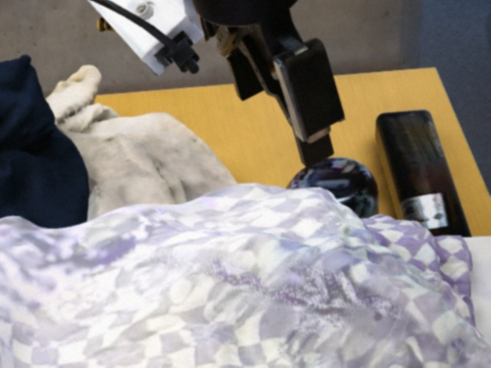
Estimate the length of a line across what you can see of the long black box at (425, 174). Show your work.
Real size ≈ 4.6 cm
Opposite edges: (389, 187), (448, 167)
Size in the image = √((448 − 389)² + (187 − 167)²) = 62 px
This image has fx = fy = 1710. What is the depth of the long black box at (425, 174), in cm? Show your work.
Distance from the camera = focal length × real size ÷ size in the image = 1710 × 4.6 ÷ 62 = 126.9 cm
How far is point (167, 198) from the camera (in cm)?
119.2
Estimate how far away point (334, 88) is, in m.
1.079
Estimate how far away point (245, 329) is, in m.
0.924
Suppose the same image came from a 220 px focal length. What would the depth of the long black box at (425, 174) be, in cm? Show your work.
Distance from the camera = focal length × real size ÷ size in the image = 220 × 4.6 ÷ 62 = 16.3 cm
